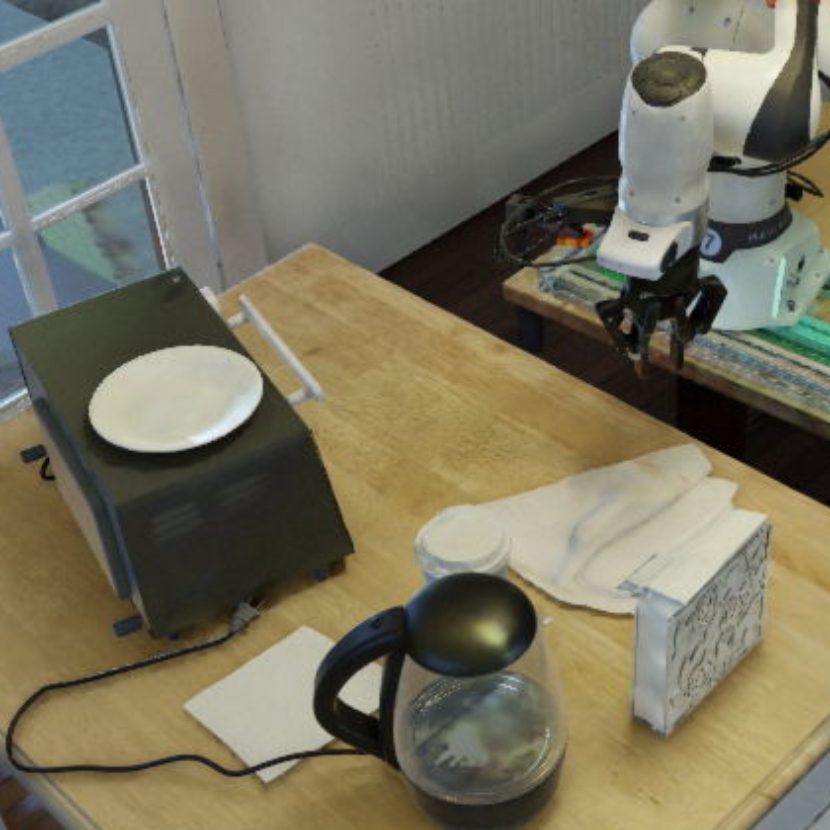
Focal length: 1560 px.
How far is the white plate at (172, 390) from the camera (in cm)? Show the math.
True span ~ 17.3 cm
Edge pixels: (88, 416), (262, 381)
Span in the image = sqrt((262 - 88)**2 + (416 - 381)**2) = 177 px
Depth = focal length * true span / span in the image = 1560 * 17.3 / 177 = 152.5 cm
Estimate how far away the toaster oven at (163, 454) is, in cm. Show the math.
True span ~ 29.1 cm
Edge pixels: (63, 494), (321, 392)
Span in the image = sqrt((321 - 63)**2 + (494 - 392)**2) = 277 px
Depth = focal length * true span / span in the image = 1560 * 29.1 / 277 = 163.9 cm
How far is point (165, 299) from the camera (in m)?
1.712
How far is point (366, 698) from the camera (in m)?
1.503
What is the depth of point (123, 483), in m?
1.480
